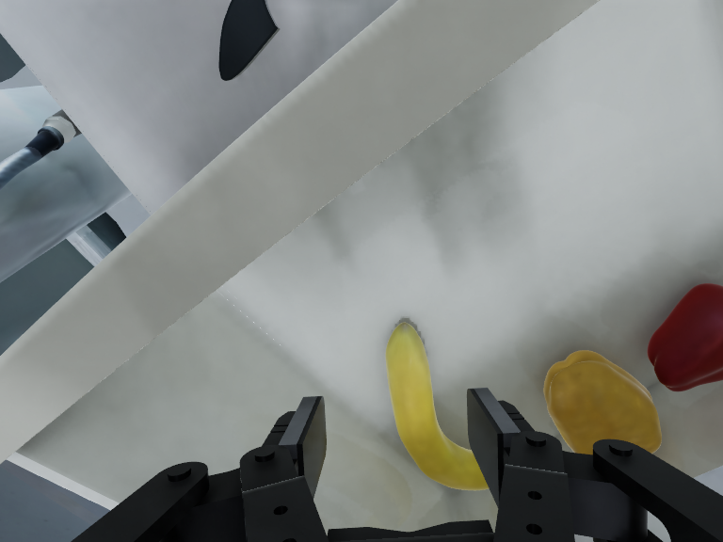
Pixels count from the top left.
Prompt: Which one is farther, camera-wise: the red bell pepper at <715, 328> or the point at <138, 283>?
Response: The red bell pepper at <715, 328>

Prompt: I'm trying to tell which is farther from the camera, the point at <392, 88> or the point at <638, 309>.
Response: The point at <638, 309>

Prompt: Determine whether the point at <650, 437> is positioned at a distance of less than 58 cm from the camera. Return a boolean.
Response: True

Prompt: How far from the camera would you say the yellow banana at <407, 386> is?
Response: ~28.5 cm

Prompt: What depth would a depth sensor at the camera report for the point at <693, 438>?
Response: ~29.2 cm

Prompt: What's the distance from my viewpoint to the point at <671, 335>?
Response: ~27.8 cm

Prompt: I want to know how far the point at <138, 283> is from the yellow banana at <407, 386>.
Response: ~20.9 cm

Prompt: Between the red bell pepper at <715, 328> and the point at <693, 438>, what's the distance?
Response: ~10.2 cm

